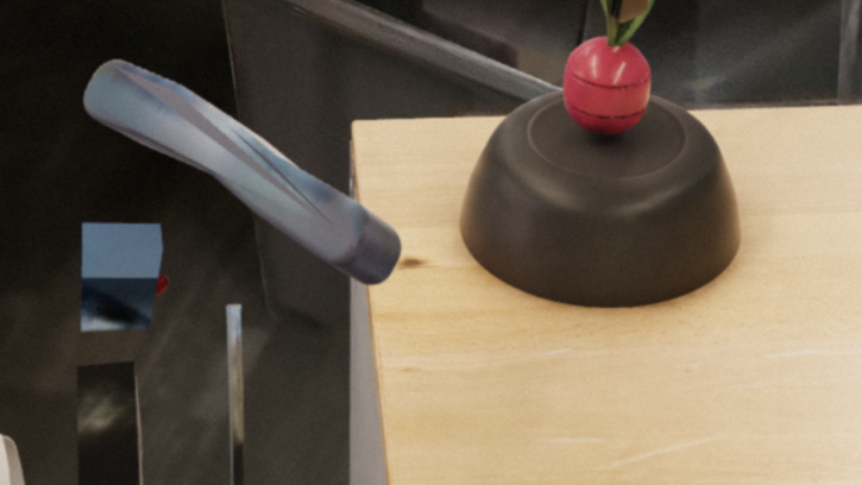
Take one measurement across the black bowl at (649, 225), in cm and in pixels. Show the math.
Real size ≈ 16.2 cm
Edge pixels: (464, 194), (738, 205)
Size in pixels = √((738 - 464)² + (205 - 194)²) = 274 px
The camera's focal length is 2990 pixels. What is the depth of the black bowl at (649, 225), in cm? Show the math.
Depth = focal length × real size / size in pixels = 2990 × 16.2 / 274 = 176.8 cm
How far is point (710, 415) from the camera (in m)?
1.66
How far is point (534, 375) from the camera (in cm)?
168.3
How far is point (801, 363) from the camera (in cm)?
170.4
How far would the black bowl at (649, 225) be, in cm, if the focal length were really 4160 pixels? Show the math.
Depth = focal length × real size / size in pixels = 4160 × 16.2 / 274 = 246.0 cm
